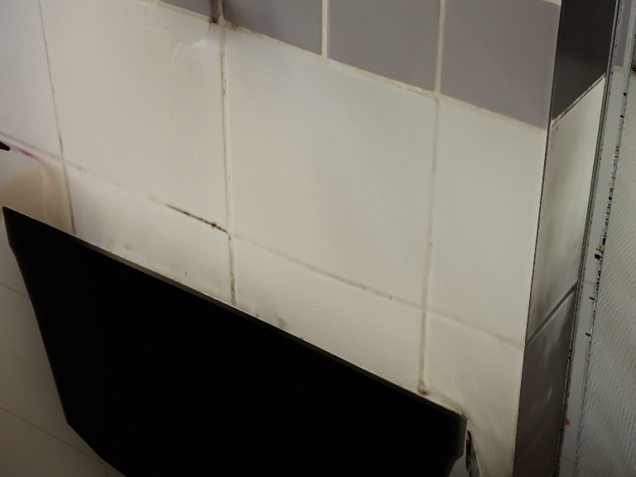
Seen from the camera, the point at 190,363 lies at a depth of one hundred thirty-seven centimetres.
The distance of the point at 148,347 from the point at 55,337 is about fifteen centimetres.
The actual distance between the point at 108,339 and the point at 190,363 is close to twelve centimetres.
